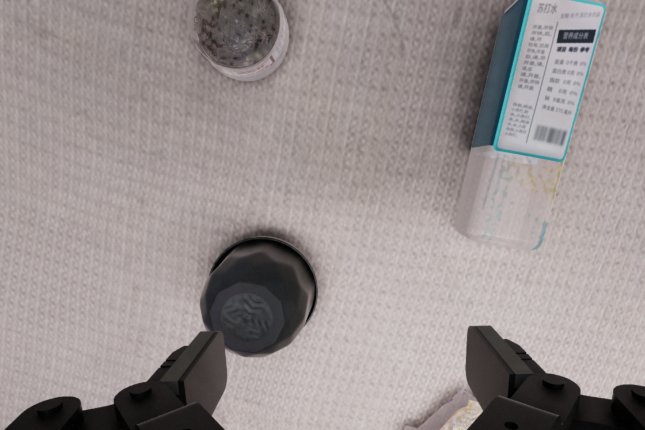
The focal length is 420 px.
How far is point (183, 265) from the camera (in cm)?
32.7
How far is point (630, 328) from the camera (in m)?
0.339
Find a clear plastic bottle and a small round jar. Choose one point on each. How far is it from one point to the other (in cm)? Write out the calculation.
Clear plastic bottle: pixel (520, 202), depth: about 26.7 cm
Small round jar: pixel (220, 17), depth: about 25.7 cm
Difference in the image plane: about 21.8 cm
Depth difference = 26.7 - 25.7 = 1.0 cm
Straight-line distance = sqrt(difference in the image plane^2 + depth difference^2) = sqrt(21.8^2 + 1.0^2) = 21.8 cm
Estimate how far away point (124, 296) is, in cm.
33.2
